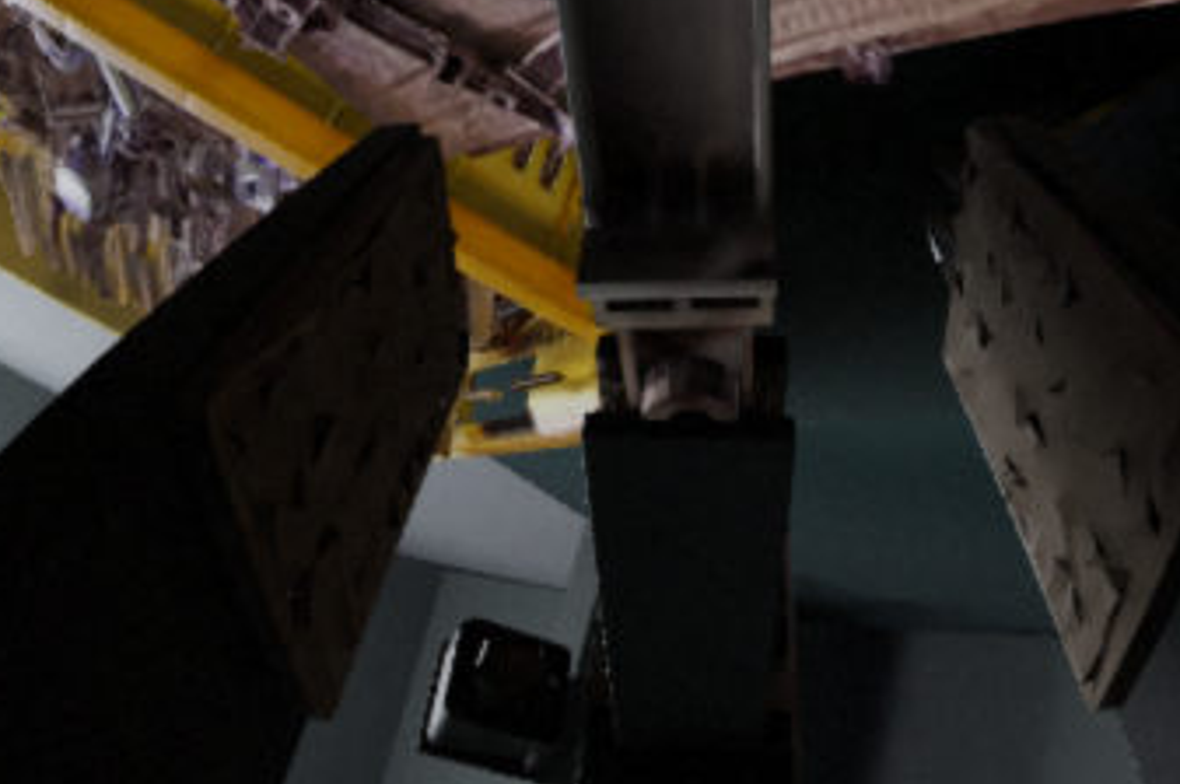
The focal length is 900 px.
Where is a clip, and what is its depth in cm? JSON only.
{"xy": [653, 211], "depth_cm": 9.6}
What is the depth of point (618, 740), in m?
0.147
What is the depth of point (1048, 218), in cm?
5.9
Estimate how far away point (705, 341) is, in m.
0.108
